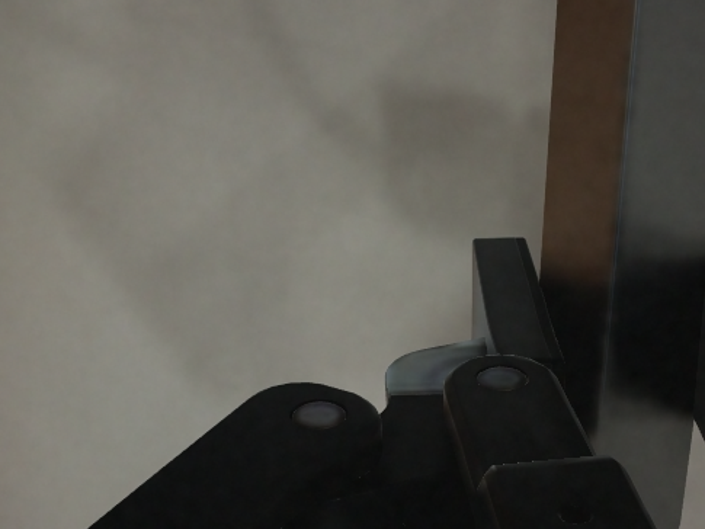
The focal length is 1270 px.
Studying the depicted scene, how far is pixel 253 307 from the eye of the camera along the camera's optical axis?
343 mm

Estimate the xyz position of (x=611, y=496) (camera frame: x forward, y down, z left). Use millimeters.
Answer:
(98, 18, -20)

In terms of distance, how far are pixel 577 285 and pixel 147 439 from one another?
30.1 cm

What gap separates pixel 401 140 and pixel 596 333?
0.430 ft

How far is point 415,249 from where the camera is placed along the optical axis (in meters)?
0.279

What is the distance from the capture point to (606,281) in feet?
0.467

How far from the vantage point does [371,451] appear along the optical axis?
119 millimetres

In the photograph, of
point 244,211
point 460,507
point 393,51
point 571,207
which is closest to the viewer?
point 460,507

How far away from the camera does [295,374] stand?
33.6 cm

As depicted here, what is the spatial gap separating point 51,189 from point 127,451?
0.094 metres

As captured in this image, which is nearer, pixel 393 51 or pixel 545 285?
pixel 545 285

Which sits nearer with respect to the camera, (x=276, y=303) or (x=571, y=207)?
(x=571, y=207)

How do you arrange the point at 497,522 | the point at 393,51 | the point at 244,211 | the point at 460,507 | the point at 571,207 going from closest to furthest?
the point at 497,522, the point at 460,507, the point at 571,207, the point at 393,51, the point at 244,211

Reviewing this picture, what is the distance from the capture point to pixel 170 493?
10.9cm

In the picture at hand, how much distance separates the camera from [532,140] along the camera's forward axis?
0.786 ft

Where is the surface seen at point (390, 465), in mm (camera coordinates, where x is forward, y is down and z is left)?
(122, 19, -4)

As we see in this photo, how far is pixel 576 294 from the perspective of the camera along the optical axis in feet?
0.482

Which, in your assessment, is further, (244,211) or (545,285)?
(244,211)

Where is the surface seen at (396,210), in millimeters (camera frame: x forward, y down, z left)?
(280, -12, -10)

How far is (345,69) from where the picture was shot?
28.0cm

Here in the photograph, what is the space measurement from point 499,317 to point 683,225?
0.025 m

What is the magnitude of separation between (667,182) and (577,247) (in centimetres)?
1.2

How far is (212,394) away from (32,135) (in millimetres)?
116
